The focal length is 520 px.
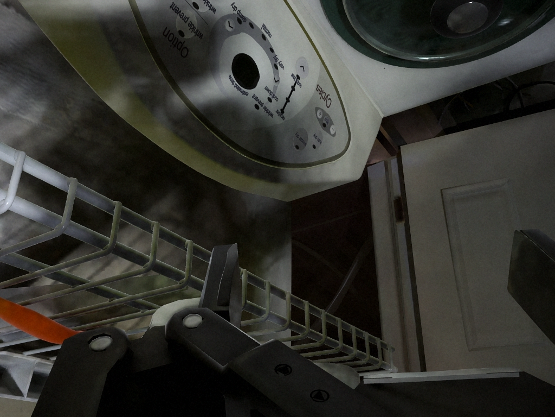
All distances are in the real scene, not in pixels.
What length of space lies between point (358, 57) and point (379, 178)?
146.8 cm

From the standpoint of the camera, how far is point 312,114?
0.516 metres

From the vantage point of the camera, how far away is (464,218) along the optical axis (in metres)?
1.696

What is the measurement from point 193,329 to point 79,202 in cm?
57.3

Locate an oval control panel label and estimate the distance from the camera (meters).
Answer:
[298, 137], 0.505 meters

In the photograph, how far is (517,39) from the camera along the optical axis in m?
0.523

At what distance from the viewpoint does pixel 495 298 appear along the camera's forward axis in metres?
1.546

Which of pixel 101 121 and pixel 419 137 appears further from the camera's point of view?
pixel 419 137

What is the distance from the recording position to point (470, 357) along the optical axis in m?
1.506

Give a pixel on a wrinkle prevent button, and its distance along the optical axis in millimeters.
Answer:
[187, 24], 381 millimeters

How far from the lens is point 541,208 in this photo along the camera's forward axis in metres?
1.597

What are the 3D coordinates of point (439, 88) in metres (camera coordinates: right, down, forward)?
(0.182, -0.135, 0.589)

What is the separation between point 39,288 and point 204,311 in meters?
0.333

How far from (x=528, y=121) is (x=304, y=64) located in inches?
58.82

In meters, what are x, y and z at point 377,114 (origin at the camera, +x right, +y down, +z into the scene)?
(0.117, -0.109, 0.612)

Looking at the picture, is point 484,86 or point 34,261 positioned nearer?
point 34,261

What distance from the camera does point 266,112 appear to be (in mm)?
464

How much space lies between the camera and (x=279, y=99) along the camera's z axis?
47.4 cm

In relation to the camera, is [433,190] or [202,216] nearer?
[202,216]
